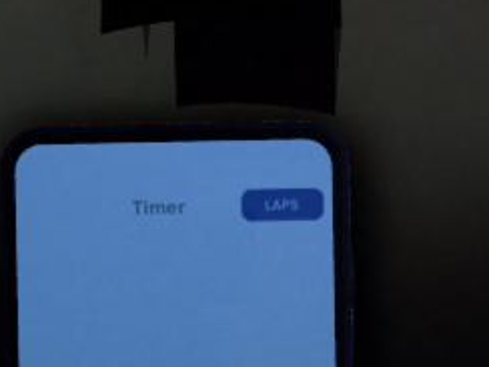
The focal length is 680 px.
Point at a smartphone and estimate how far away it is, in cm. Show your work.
Location: (135, 281)
Opposite edges: (4, 364), (352, 358)
Apparent span = sqrt((352 - 4)^2 + (364 - 358)^2) = 348 px
Actual span: about 7.8 cm
Depth = focal length * actual span / apparent span = 680 * 7.8 / 348 = 15.2 cm
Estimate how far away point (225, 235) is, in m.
0.151
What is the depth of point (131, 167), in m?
0.151
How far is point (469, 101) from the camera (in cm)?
16.1
